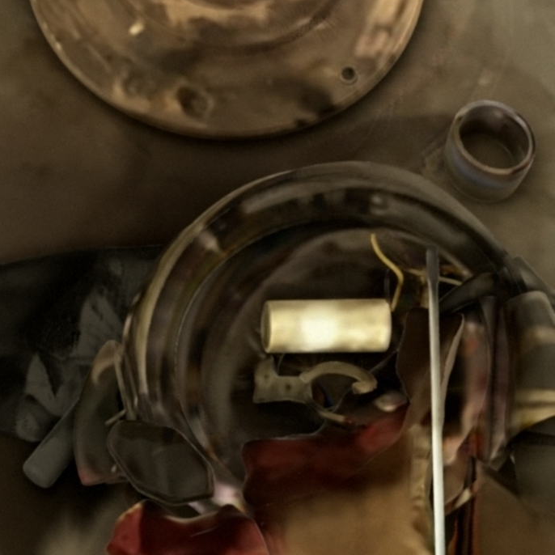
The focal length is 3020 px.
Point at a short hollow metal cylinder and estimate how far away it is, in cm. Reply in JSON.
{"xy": [486, 153], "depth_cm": 165.7}
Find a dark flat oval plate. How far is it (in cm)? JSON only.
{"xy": [178, 480], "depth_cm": 151.7}
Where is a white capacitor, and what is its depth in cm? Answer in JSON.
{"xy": [298, 327], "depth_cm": 157.3}
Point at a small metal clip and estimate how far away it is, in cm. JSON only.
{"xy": [281, 385], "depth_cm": 156.5}
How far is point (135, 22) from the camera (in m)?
1.647
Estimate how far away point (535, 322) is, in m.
1.541
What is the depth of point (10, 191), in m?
1.641
